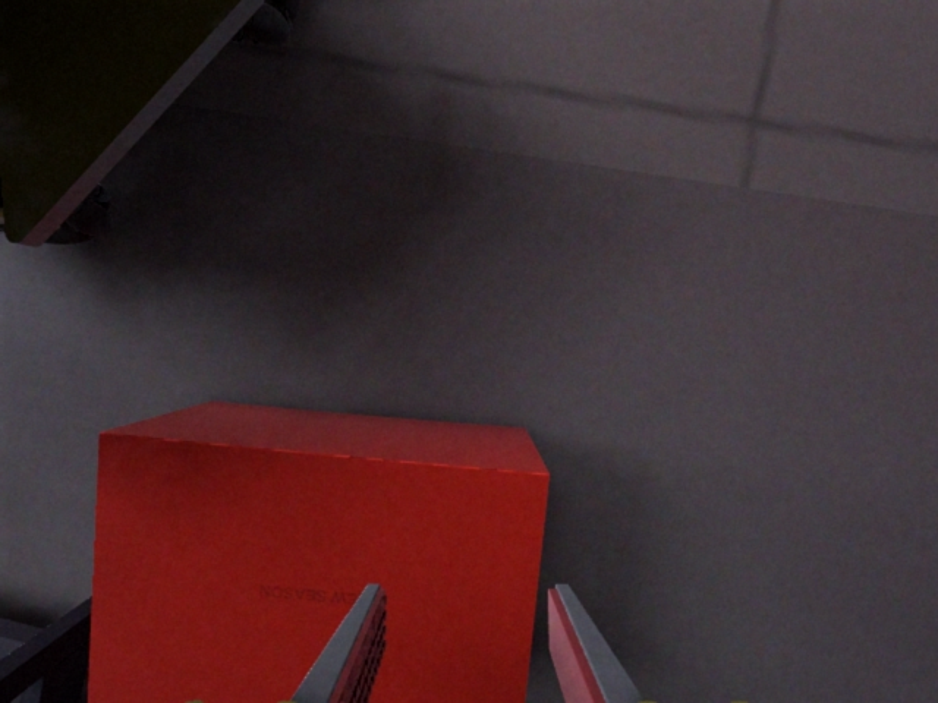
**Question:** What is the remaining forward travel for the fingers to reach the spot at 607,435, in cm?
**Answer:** Close to 22.5 centimeters.

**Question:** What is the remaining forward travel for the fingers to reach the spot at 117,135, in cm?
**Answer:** Close to 4.8 centimeters.

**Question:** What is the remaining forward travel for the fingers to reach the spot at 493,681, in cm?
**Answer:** Close to 13.4 centimeters.

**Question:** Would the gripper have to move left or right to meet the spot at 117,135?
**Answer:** left

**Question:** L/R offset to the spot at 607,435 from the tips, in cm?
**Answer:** 13.5 centimeters to the right or so.

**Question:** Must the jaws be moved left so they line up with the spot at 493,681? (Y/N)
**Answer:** N

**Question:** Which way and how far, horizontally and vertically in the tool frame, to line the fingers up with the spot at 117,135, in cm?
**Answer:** Move the gripper 19.3 centimeters to the left and 22.2 centimeters up.

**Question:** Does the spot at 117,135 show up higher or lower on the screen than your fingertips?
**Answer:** In the frame, the spot at 117,135 appears higher than the fingertips.

